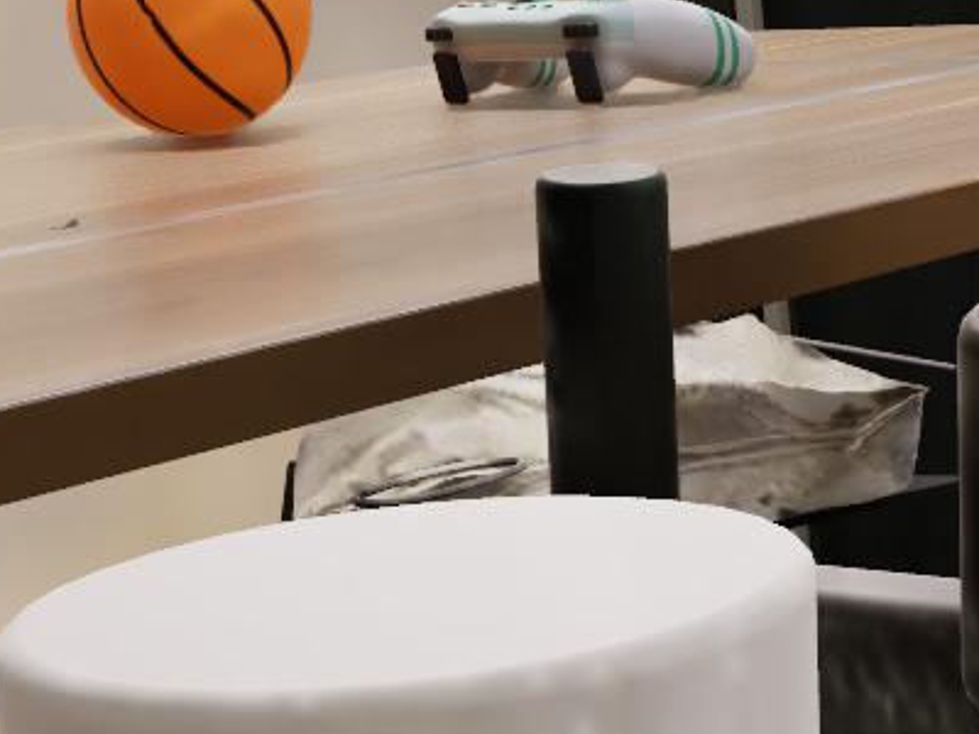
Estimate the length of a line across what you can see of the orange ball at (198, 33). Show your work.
Real size ≈ 11.2 cm
Edge pixels: (69, 33), (310, 33)
Size in pixels = 310 - 69 = 241 px
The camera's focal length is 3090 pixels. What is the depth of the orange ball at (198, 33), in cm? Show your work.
Depth = focal length * real size / size in pixels = 3090 * 11.2 / 241 = 143.6 cm
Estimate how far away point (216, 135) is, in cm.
149.3
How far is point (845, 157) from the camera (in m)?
1.17
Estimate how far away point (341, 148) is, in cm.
137.5
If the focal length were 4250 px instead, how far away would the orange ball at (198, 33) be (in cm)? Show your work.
Depth = focal length * real size / size in pixels = 4250 * 11.2 / 241 = 197.5 cm
